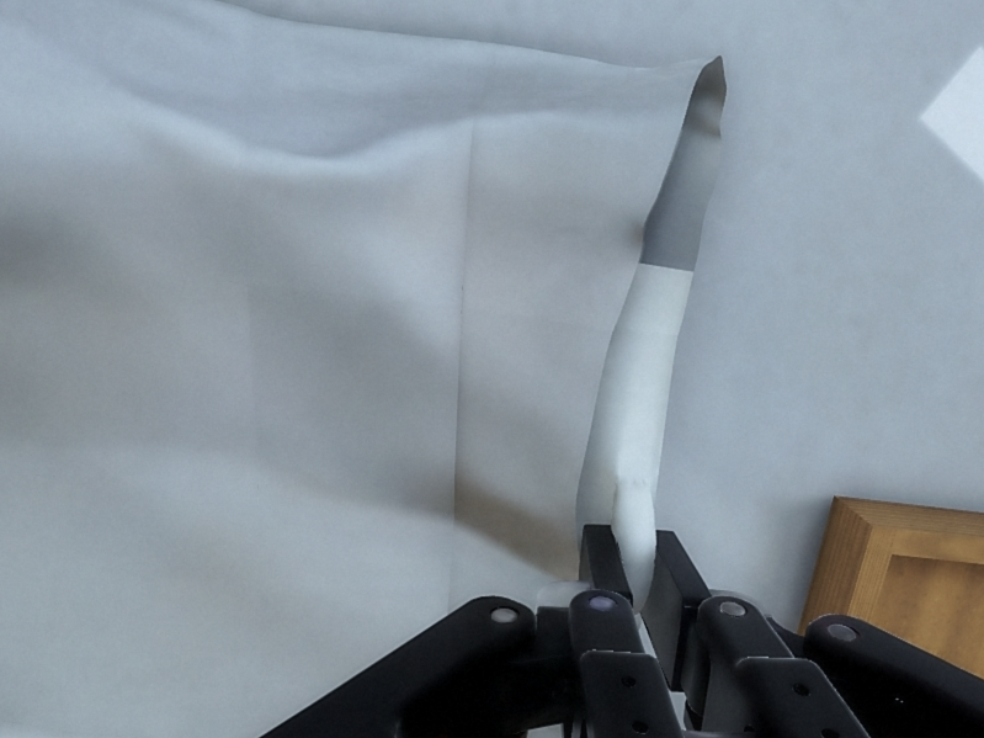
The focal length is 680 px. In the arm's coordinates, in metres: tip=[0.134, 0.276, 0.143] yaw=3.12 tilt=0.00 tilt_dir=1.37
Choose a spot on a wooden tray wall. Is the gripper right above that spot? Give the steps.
Wooden tray wall: pixel (934, 540)
Going straight down, the gripper lands at: (600, 493)
Offset right in the image ~ 0.095 m
Offset up in the image ~ 0.000 m
Image right, in the arm's axes = (cos(yaw), sin(yaw)) = (cos(3.12), sin(3.12)) = (-1.000, 0.022)
Image up, in the arm's axes = (-sin(yaw), cos(yaw)) = (-0.022, -1.000)
Move = offset right * image right + offset up * image up = 0.095 * (-1.000, 0.022) + 0.000 * (-0.022, -1.000) = (-0.095, 0.002) m
New position = tip + move = (0.134, 0.276) + (-0.095, 0.002) = (0.039, 0.278) m
Distance to move = sqrt((-0.095)**2 + 0.002**2) = 0.095 m
Lined up (within 0.02 m)? 0.095 >= 0.02, so no
